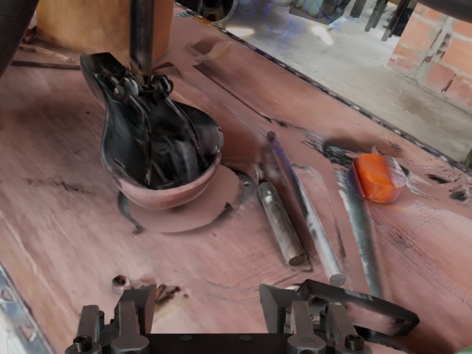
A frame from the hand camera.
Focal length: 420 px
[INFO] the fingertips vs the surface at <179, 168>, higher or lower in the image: lower
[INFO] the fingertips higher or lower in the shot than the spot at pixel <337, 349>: higher
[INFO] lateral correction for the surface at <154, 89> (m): 0.05 left
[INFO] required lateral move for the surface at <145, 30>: left
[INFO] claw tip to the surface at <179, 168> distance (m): 0.24
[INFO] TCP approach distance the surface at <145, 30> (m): 0.19
